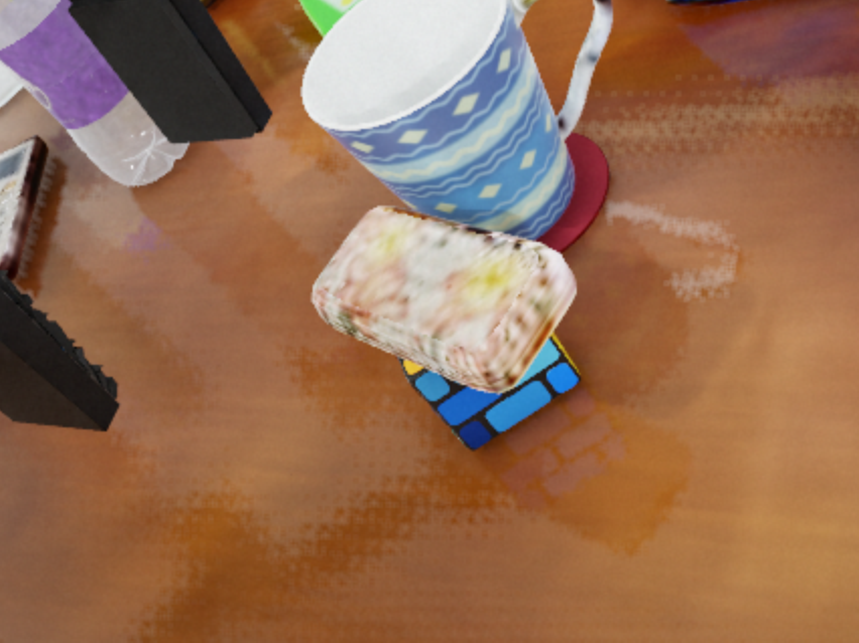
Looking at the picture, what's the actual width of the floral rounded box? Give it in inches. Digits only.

2.2

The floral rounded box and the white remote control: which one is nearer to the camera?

floral rounded box

